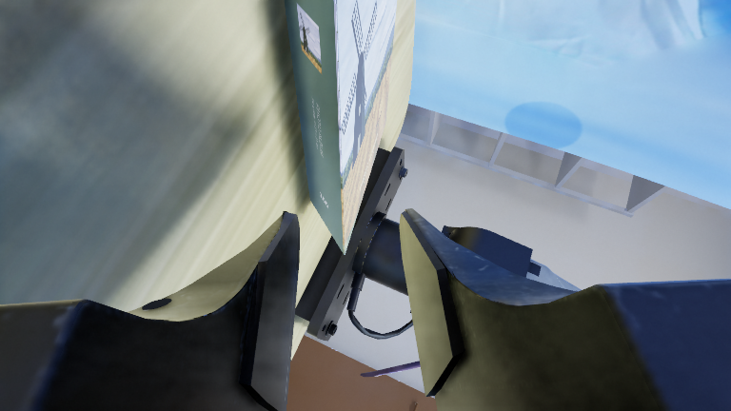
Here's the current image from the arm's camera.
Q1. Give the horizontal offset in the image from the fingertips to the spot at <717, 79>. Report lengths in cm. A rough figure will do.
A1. right: 31 centimetres

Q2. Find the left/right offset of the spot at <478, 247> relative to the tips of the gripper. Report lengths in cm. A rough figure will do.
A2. right: 11 centimetres

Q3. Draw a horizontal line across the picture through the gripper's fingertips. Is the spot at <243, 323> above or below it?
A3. below

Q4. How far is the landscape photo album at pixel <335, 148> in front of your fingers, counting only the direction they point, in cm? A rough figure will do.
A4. 4 centimetres

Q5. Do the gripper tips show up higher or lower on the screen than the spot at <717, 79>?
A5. lower

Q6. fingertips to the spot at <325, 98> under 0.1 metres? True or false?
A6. true

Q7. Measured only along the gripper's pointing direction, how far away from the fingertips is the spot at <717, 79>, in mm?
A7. 166 millimetres

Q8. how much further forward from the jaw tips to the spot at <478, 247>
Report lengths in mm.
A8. 70 millimetres

